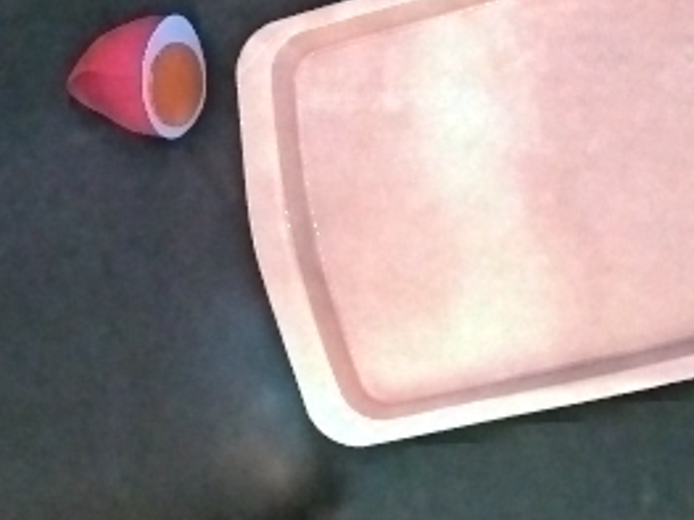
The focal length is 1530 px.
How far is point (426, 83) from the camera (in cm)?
52.5
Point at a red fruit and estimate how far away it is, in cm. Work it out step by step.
Location: (112, 77)
Edge pixels: (71, 76), (205, 76)
Span in the image = 205 - 71 = 134 px
Actual span ≈ 4.7 cm
Distance = focal length · actual span / span in the image = 1530 · 4.7 / 134 = 53.7 cm
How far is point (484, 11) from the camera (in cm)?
52.6
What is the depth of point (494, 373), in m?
0.50
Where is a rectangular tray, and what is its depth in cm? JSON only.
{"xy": [661, 151], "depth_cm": 50.4}
